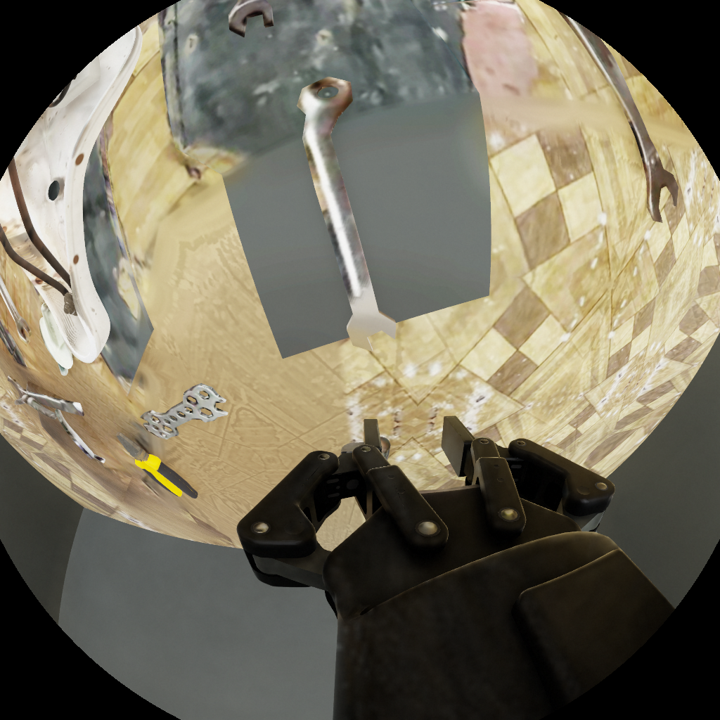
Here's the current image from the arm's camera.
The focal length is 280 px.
how far between the yellow black pliers at (x=150, y=468) and the spot at (x=319, y=337)
Don't use digits.
thirty-seven centimetres
Calculate the distance from the spanner at (x=365, y=301) to the curved metal bars at (x=66, y=408). Don't use digits.
forty-four centimetres
Which is nearer to the camera, would you say: the curved metal bars at (x=66, y=408) or the spanner at (x=365, y=301)?
the spanner
In terms of distance to the camera, which is greater: the spot at (x=112, y=202) or the yellow black pliers at (x=150, y=468)?
the yellow black pliers at (x=150, y=468)
Distance of the grey multi hole bicycle wrench at (x=185, y=418) from the lens? Don't use digits.
twenty-five centimetres
